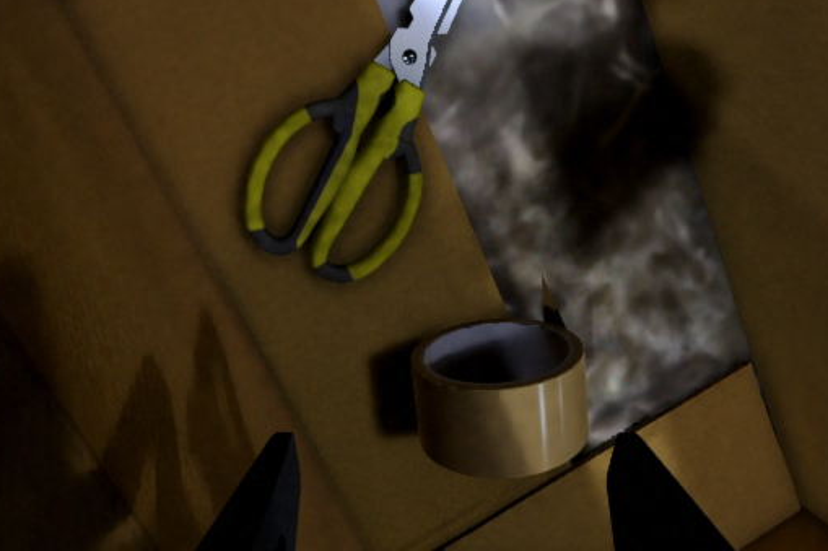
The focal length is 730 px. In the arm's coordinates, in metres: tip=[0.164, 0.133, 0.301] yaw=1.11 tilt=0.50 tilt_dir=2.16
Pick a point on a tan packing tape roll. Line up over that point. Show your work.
Tan packing tape roll: at (529, 423)
Spot straight below the gripper: (292, 193)
Error right in the picture ≈ 0.099 m
Error up in the picture ≈ -0.100 m
Picture right, in the arm's axes = (cos(yaw), sin(yaw)) = (cos(1.11), sin(1.11)) = (0.445, 0.896)
Picture up, in the arm's axes = (-sin(yaw), cos(yaw)) = (-0.896, 0.445)
Move = error right * picture right + error up * picture up = 0.099 * (0.445, 0.896) + (-0.100) * (-0.896, 0.445) = (0.134, 0.044) m
Goal = tip + move = (0.164, 0.133) + (0.134, 0.044) = (0.298, 0.177) m
Length of the move = sqrt(0.134^2 + 0.044^2) = 0.141 m
Lined up already (within 0.02 m)? 0.141 >= 0.02, so no
